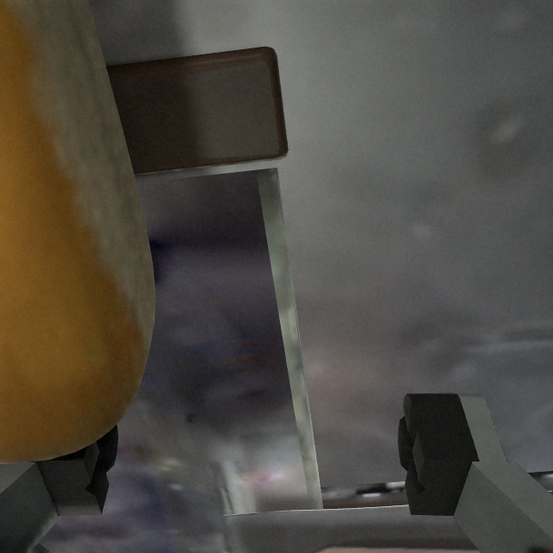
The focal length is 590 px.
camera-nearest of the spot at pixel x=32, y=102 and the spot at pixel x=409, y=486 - The spot at pixel x=32, y=102.
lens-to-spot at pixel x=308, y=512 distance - 16.7 centimetres.
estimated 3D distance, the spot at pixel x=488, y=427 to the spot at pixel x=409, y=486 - 1.9 centimetres.
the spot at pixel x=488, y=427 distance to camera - 10.8 centimetres.
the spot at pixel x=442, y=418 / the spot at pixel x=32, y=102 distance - 8.7 centimetres.
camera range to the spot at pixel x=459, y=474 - 10.5 centimetres.
